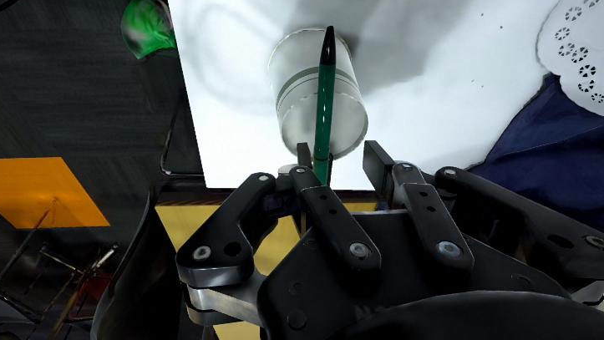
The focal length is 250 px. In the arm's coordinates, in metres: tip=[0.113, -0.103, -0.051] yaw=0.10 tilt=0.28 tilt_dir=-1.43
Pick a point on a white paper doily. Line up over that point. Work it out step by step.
White paper doily: pixel (590, 30)
Where the gripper would land: (329, 136)
Offset right in the picture ≈ 0.262 m
Offset up in the picture ≈ 0.041 m
Picture right, in the arm's axes = (cos(yaw), sin(yaw)) = (cos(0.10), sin(0.10)) = (0.995, 0.100)
Picture up, in the arm's axes = (-sin(yaw), cos(yaw)) = (-0.100, 0.995)
Move = offset right · picture right + offset up · picture up = 0.262 · (0.995, 0.100) + 0.041 · (-0.100, 0.995) = (0.257, 0.067) m
New position = tip + move = (0.113, -0.103) + (0.257, 0.067) = (0.370, -0.036) m
Distance to move = √(0.257² + 0.067²) = 0.266 m
Lined up before moving (within 0.02 m)? 0.266 ≥ 0.02, so no
